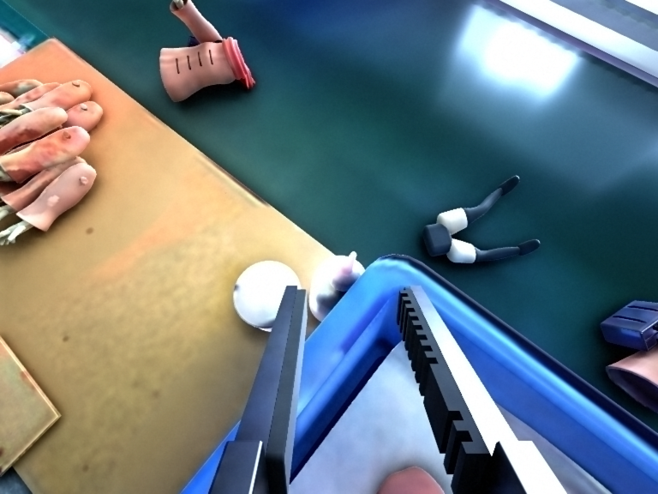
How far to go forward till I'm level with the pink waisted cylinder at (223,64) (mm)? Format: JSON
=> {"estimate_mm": 248}
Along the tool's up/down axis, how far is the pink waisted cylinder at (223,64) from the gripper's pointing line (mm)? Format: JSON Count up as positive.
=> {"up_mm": 102}
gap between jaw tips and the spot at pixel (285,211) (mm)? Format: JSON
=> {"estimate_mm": 190}
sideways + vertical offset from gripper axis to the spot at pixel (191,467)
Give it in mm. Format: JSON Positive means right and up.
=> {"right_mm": -94, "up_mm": -146}
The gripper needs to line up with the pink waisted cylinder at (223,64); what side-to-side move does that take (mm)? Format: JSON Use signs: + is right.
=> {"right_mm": -108}
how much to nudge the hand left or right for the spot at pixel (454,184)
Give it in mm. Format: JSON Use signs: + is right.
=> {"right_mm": 110}
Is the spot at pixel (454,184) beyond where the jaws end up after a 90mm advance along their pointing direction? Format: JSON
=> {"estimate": true}
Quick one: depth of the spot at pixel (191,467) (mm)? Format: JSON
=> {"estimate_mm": 194}
